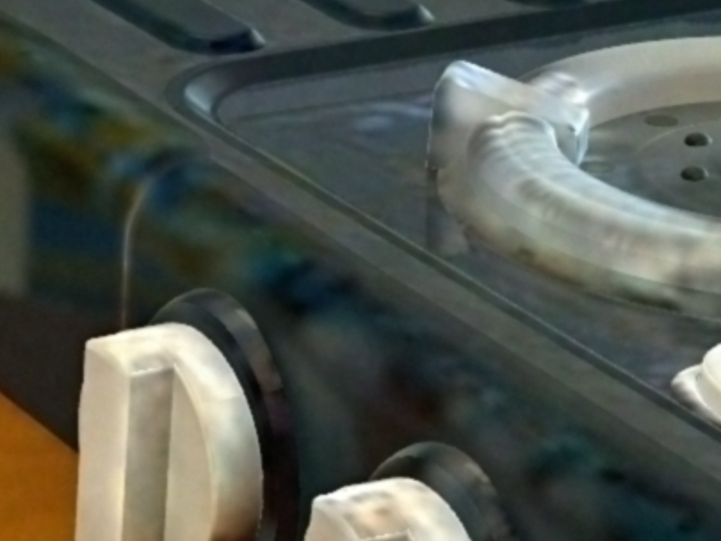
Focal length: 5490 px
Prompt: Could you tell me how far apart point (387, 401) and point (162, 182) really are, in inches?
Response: approx. 2.2 inches

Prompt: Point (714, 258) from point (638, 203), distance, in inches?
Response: approx. 0.5 inches

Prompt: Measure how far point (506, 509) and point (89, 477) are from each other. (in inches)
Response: approx. 2.5 inches

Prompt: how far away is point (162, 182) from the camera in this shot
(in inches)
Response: approx. 24.5 inches

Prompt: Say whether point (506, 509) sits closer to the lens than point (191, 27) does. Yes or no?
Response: yes

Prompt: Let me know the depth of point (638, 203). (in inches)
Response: approx. 23.5 inches

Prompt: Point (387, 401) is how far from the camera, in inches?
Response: approx. 22.7 inches

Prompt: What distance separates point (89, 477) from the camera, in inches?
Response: approx. 23.8 inches

